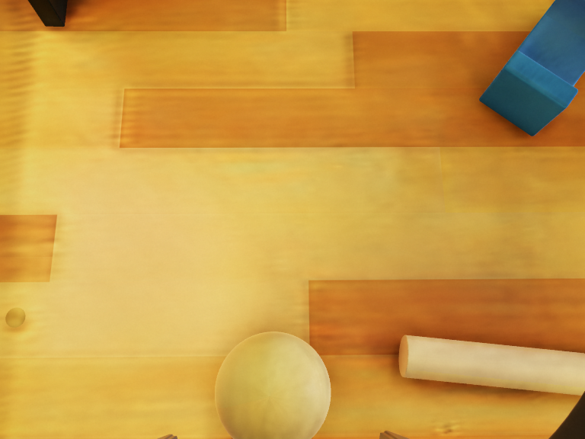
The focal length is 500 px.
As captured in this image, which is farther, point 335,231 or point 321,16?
point 321,16

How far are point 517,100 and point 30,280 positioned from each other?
21.9 centimetres

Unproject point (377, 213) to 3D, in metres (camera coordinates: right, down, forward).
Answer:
(0.037, -0.003, 0.215)

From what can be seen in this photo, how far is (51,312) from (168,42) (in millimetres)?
133

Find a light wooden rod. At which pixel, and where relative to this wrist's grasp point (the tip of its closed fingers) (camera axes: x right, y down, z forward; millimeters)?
(557,378), offset (103, -10, 31)

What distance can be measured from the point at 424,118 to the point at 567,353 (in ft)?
0.373

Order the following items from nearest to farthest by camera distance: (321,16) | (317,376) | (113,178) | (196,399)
(317,376) < (196,399) < (113,178) < (321,16)

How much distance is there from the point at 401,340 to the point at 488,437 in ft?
0.163

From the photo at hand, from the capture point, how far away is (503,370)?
0.184 meters

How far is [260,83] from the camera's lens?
0.756 ft

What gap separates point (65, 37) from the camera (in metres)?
0.235

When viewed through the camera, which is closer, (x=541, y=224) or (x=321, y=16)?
(x=541, y=224)

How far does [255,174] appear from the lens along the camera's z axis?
8.63 inches

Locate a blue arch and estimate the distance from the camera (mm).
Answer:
(532, 92), 202 mm

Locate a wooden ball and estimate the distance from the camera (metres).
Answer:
[277,366], 0.161 metres

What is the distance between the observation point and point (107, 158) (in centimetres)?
22.0

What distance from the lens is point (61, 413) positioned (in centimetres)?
19.3

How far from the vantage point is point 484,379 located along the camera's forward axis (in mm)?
185

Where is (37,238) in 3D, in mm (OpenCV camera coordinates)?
(-108, 8, 211)

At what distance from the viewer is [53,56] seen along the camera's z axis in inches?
9.16
